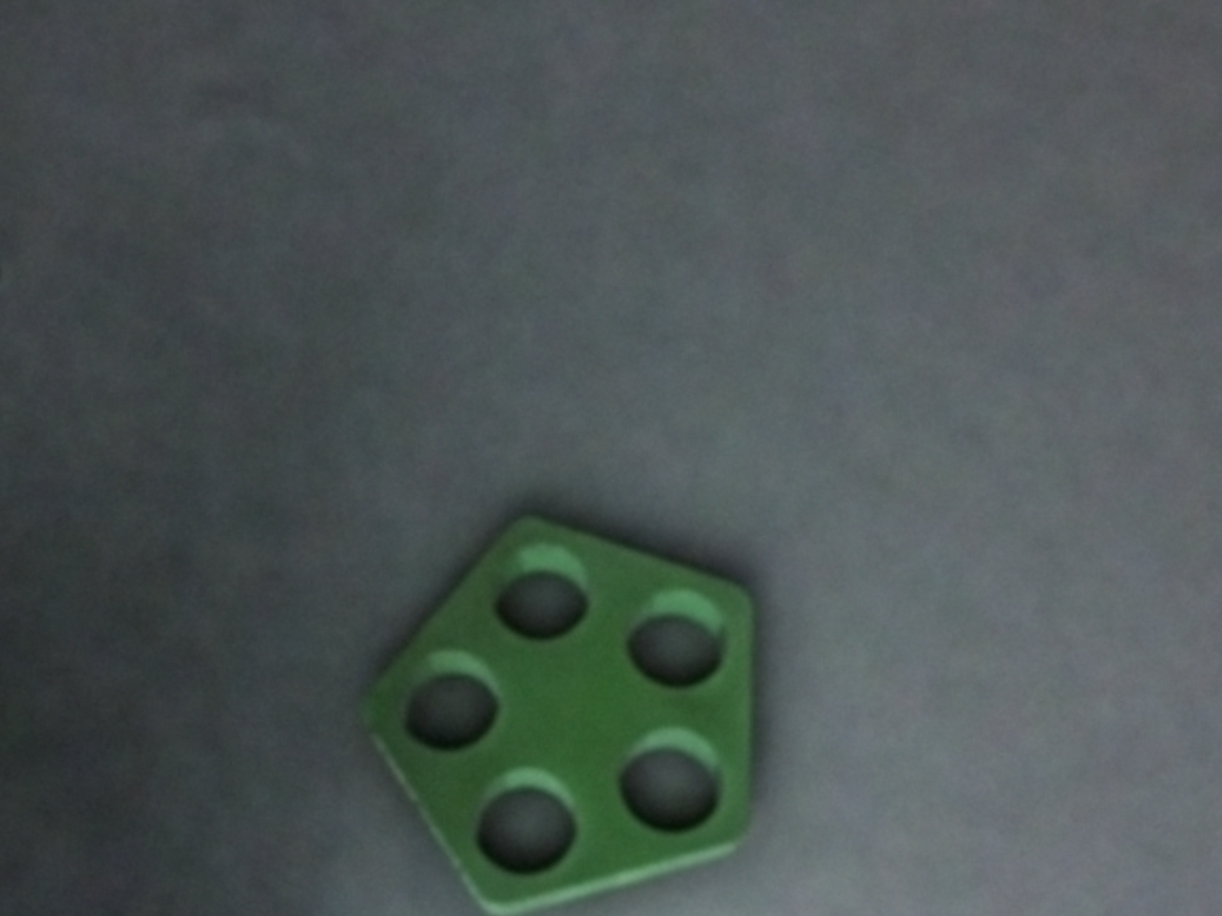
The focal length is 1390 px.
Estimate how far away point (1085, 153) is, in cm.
20.6
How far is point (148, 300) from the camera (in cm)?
20.8
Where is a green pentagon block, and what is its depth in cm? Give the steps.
Location: (543, 720)
Edge pixels: (384, 753), (753, 650)
Span in pixels = √((753 - 384)² + (753 - 650)²) = 383 px
Actual span ≈ 4.8 cm
Depth = focal length · actual span / span in pixels = 1390 · 4.8 / 383 = 17.4 cm
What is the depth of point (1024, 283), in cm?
20.0
